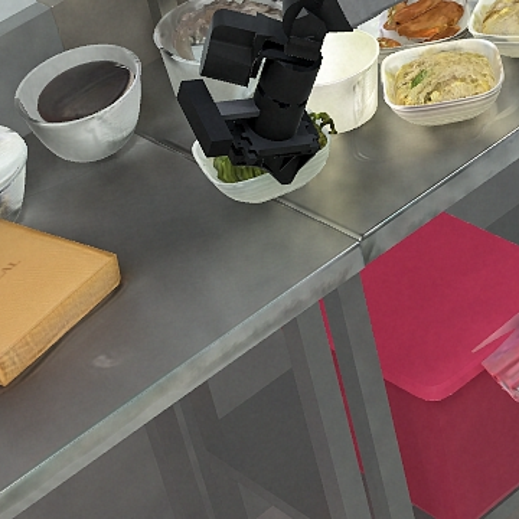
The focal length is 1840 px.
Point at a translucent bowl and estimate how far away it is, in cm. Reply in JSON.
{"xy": [84, 117], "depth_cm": 229.8}
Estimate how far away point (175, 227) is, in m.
2.196
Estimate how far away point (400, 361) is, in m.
2.411
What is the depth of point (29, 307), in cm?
204.9
